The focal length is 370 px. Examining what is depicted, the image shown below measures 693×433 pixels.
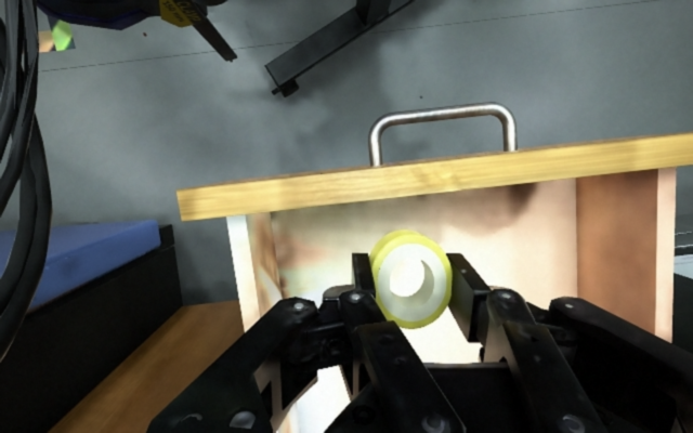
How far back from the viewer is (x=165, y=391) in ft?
1.894

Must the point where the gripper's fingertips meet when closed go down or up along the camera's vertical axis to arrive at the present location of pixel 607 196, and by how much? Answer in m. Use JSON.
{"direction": "up", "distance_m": 0.042}

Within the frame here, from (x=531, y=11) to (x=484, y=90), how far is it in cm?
23.3

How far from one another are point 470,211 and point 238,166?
819 mm

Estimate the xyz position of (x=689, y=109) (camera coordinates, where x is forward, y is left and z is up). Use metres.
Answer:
(1.033, -0.959, 0.299)

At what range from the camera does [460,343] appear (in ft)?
1.110

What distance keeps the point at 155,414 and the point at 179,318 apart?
0.373m

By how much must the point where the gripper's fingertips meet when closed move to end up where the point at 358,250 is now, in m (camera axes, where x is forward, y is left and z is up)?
(0.153, 0.015, -0.003)

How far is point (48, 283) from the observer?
579 mm

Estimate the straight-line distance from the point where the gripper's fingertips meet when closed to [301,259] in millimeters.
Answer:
167

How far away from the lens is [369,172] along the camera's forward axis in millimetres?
214

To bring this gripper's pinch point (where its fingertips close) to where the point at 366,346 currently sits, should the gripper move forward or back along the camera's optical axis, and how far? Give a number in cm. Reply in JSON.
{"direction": "back", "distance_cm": 7.9}

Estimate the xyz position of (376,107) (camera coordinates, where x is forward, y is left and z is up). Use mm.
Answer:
(1007, -81, 297)

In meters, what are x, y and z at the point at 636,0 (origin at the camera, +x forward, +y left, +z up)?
(0.986, -0.774, 0.577)

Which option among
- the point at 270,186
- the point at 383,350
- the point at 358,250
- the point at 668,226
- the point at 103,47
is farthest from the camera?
the point at 103,47

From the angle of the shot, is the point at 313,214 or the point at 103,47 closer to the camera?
the point at 313,214

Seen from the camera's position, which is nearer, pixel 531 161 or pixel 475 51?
pixel 531 161

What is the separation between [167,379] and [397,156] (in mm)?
748

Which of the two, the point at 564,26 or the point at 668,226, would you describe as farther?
the point at 564,26

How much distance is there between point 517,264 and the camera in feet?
1.079

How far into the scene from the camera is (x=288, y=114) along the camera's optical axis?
1.003m

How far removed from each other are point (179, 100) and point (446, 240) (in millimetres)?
918

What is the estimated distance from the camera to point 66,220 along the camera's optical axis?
1.028 m

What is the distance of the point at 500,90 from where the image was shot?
101.0cm

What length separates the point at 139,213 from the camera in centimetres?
103.1

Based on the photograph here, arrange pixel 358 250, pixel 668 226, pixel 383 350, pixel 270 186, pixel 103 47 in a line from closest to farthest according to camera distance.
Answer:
pixel 383 350
pixel 270 186
pixel 668 226
pixel 358 250
pixel 103 47

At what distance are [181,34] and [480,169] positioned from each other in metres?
1.013
